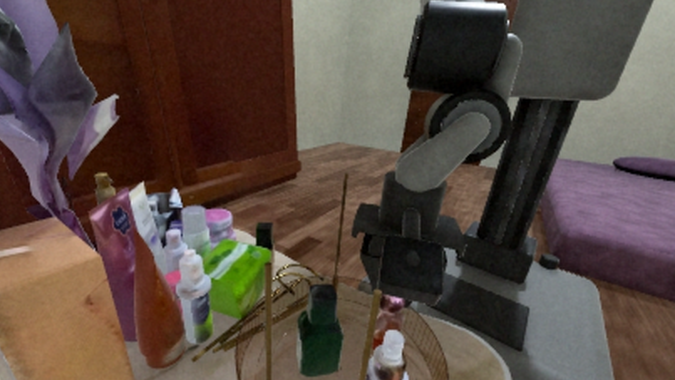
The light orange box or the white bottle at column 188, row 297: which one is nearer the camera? the light orange box
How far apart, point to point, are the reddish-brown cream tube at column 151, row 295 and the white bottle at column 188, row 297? about 2.2 in
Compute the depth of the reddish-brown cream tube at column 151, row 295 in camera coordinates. about 11.7 in
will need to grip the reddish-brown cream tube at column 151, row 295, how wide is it about 1.7 in
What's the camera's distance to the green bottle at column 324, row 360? about 12.4 in
